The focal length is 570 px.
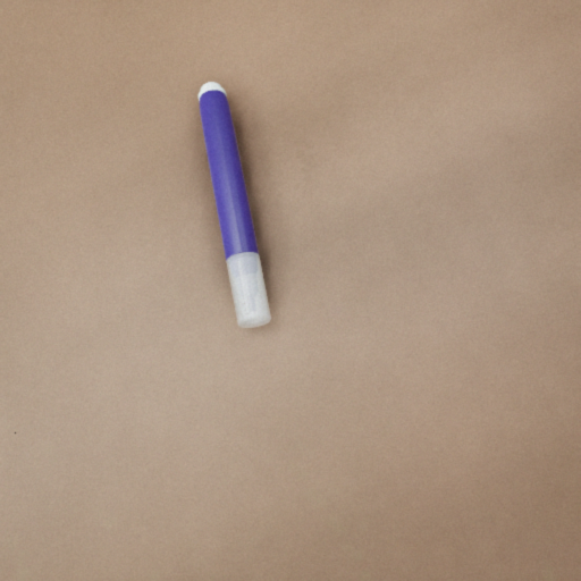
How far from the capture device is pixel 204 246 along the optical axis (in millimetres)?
298

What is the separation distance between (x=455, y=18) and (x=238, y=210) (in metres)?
0.151

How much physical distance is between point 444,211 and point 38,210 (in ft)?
0.740

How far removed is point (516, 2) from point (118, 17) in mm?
229

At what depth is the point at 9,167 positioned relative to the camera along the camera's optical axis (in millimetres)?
342

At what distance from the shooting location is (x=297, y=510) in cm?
25.4

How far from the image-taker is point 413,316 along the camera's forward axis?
10.37 inches

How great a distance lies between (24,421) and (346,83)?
0.801 feet

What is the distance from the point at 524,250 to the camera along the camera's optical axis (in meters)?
0.259

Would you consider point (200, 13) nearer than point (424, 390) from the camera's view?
No

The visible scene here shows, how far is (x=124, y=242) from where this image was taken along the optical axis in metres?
0.310

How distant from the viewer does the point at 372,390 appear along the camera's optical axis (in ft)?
0.851

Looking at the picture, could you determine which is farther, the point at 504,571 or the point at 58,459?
the point at 58,459

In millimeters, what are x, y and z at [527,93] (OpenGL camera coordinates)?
(114, 95, -277)

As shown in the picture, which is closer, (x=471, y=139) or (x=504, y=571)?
(x=504, y=571)

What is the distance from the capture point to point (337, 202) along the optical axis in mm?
286

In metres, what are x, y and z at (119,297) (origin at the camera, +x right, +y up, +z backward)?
(-0.090, -0.004, -0.302)

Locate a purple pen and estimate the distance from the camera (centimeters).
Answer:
(243, 226), 27.9 centimeters
